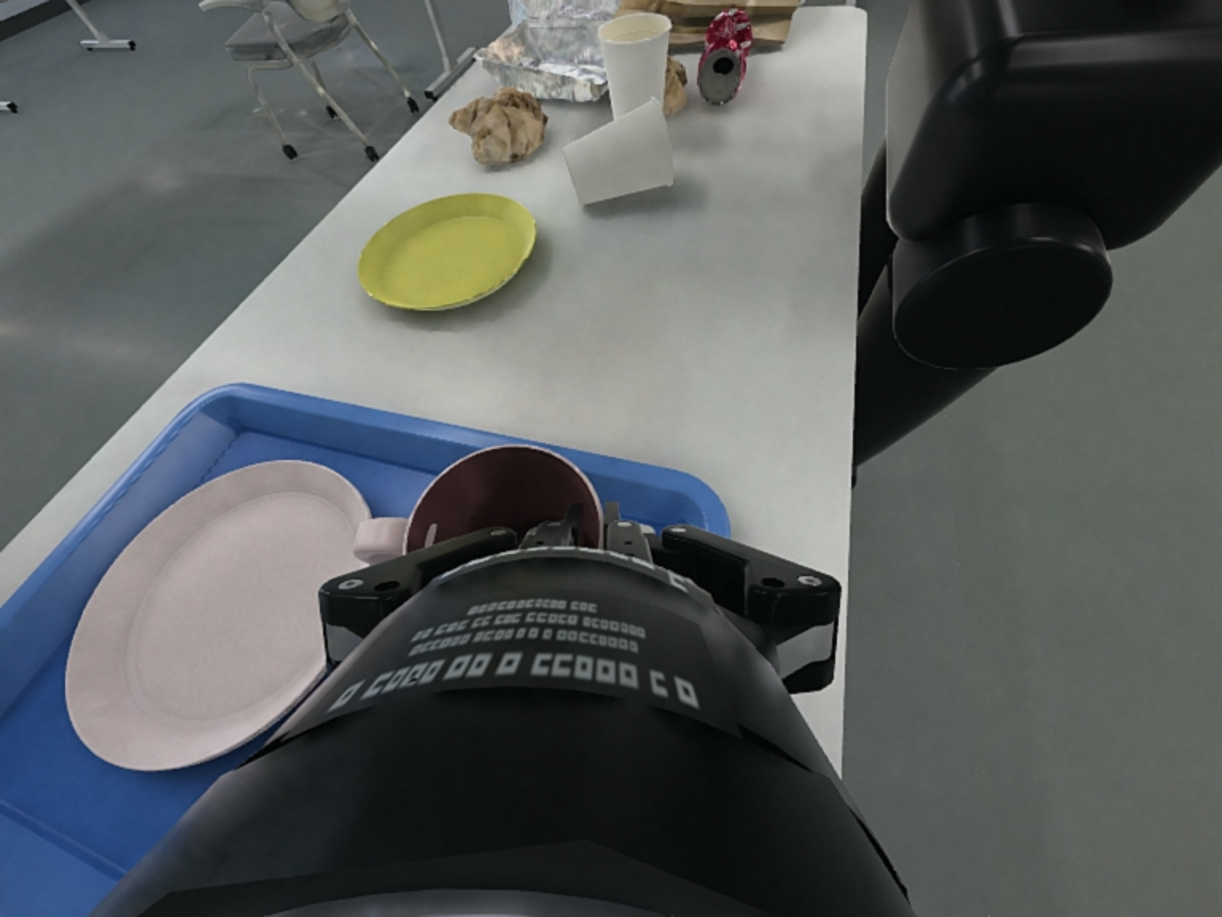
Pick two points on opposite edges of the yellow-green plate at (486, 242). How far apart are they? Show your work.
Real size ~ 18.2 cm
Edge pixels: (358, 275), (536, 230)
Size in pixels = sqrt((536 - 358)**2 + (275 - 230)**2) = 184 px
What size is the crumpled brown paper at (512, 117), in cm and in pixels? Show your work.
Real size ~ 10.8 cm
Edge pixels: (471, 149), (537, 100)
Size in pixels = sqrt((537 - 471)**2 + (149 - 100)**2) = 82 px
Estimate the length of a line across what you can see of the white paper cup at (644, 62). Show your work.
Real size ~ 6.6 cm
Edge pixels: (606, 70), (666, 58)
Size in pixels = sqrt((666 - 606)**2 + (70 - 58)**2) = 61 px
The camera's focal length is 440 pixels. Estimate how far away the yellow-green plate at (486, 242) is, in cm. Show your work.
Depth = focal length * real size / size in pixels = 440 * 18.2 / 184 = 43.5 cm
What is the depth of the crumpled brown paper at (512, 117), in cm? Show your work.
Depth = focal length * real size / size in pixels = 440 * 10.8 / 82 = 58.0 cm
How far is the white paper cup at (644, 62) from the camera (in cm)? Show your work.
Depth = focal length * real size / size in pixels = 440 * 6.6 / 61 = 47.6 cm
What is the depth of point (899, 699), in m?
0.86
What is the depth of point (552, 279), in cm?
43.2
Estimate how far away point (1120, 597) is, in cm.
90.5
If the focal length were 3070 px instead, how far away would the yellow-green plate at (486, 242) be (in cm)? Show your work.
Depth = focal length * real size / size in pixels = 3070 * 18.2 / 184 = 303.7 cm
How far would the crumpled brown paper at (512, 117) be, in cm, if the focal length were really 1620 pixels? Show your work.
Depth = focal length * real size / size in pixels = 1620 * 10.8 / 82 = 213.4 cm
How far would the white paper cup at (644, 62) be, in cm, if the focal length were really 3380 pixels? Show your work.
Depth = focal length * real size / size in pixels = 3380 * 6.6 / 61 = 365.7 cm
